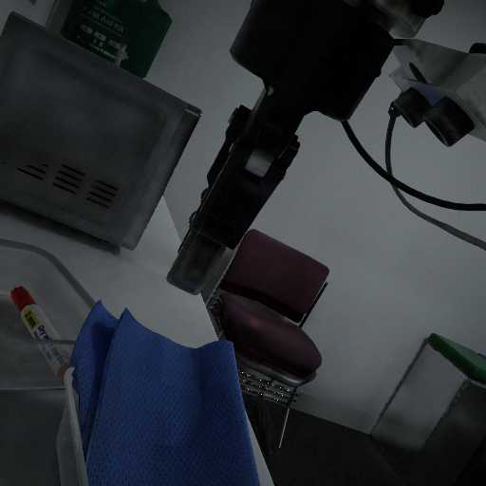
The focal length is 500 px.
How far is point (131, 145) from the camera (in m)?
0.736
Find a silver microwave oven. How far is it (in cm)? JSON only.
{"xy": [94, 171], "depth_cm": 73.5}
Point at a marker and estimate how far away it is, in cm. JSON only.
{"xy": [37, 321], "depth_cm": 44.8}
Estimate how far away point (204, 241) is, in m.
0.275
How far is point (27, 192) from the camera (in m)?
0.723
